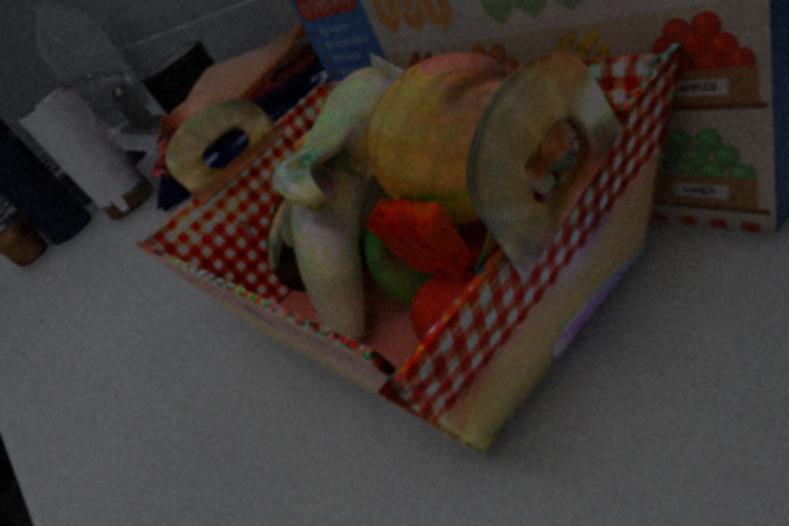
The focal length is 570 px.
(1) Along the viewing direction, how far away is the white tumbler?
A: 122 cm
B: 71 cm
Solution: B
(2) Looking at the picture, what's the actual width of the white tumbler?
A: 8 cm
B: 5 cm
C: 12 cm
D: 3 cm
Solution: A
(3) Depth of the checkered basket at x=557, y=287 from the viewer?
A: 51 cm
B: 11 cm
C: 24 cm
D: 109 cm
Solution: C
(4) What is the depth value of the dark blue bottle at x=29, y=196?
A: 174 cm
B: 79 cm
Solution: B
